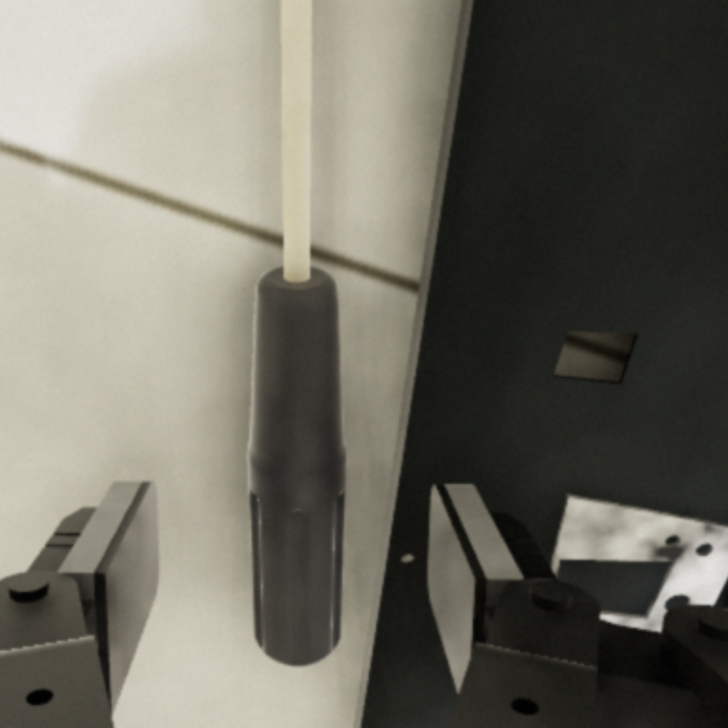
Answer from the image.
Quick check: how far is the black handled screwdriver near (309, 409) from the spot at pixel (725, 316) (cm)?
Approximately 7.7 centimeters.

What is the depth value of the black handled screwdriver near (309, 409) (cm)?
Approximately 14.2 centimeters.

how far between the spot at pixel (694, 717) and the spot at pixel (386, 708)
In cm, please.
Approximately 11.3 centimeters.

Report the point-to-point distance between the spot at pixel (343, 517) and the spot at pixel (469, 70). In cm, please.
Approximately 8.0 centimeters.

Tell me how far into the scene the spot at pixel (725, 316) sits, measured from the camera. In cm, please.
Approximately 16.1 centimeters.

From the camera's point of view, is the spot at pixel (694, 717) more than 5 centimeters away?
Yes.

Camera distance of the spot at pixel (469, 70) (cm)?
Approximately 13.3 centimeters.

